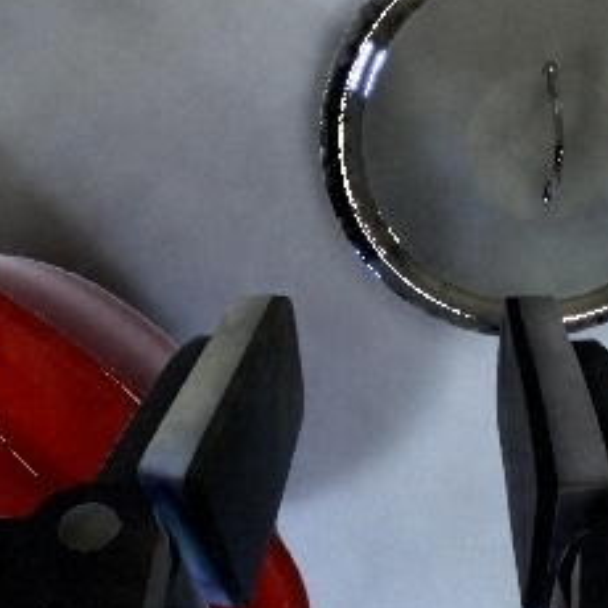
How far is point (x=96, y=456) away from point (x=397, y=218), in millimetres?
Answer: Roughly 130 millimetres
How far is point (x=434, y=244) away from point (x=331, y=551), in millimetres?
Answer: Roughly 123 millimetres
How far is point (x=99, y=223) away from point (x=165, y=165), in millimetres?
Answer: Roughly 27 millimetres
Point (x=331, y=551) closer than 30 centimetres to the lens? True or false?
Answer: True
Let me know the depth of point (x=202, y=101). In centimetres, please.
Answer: Roughly 13.4 centimetres
